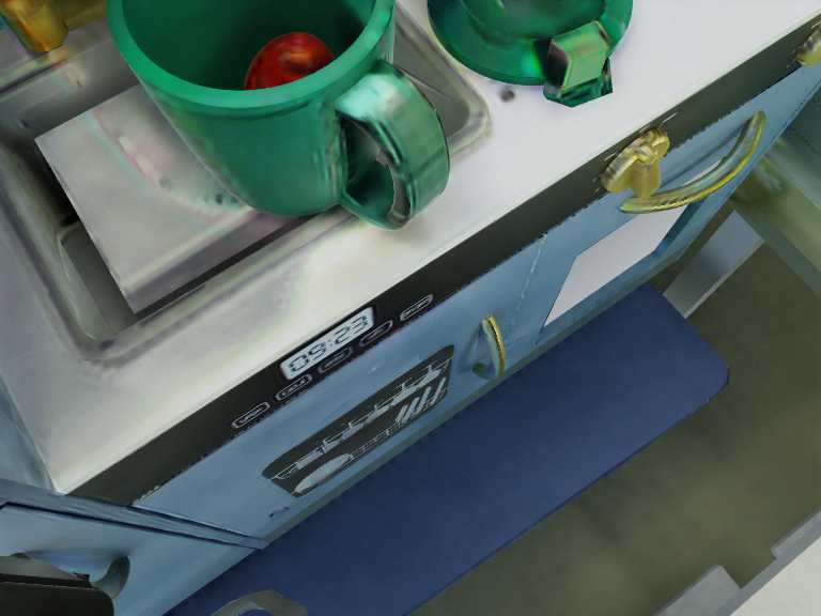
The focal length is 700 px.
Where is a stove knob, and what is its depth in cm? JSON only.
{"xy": [636, 165], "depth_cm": 35.6}
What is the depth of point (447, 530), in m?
0.68
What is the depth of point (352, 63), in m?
0.23
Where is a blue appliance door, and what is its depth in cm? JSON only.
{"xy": [381, 388], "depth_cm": 44.6}
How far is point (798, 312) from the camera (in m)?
1.26
